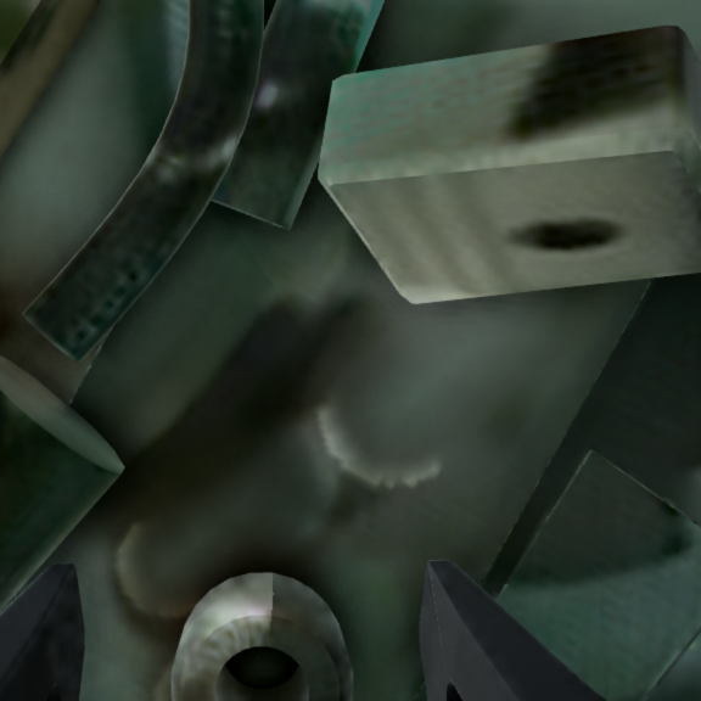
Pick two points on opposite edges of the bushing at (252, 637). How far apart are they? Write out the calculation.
True size: about 2.1 cm
Edge pixels: (181, 637), (342, 637)
Size in pixels = 342 - 181 = 161 px
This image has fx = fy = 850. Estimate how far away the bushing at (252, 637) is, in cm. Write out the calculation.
Depth = focal length * true size / size in pixels = 850 * 2.1 / 161 = 11.1 cm
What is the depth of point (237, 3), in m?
0.105
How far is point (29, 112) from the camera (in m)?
0.126
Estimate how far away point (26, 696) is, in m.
0.086
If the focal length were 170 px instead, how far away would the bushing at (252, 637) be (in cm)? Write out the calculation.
Depth = focal length * true size / size in pixels = 170 * 2.1 / 161 = 2.2 cm
